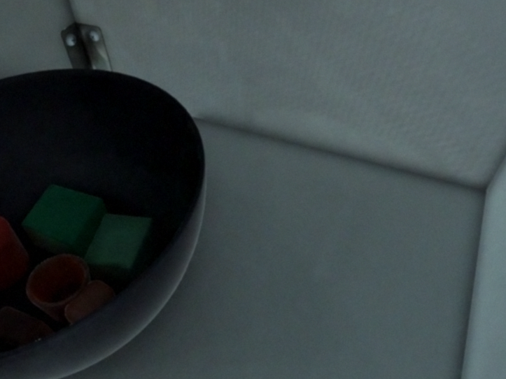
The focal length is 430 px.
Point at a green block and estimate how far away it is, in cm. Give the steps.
Location: (124, 254)
Edges: (108, 281), (134, 216)
Size in pixels = √((134 − 108)² + (281 − 216)²) = 70 px
True size ≈ 3.5 cm
Distance = focal length × true size ÷ size in pixels = 430 × 3.5 ÷ 70 = 21.5 cm
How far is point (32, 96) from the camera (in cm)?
24.2
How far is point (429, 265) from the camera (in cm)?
21.5
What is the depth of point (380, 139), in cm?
25.3
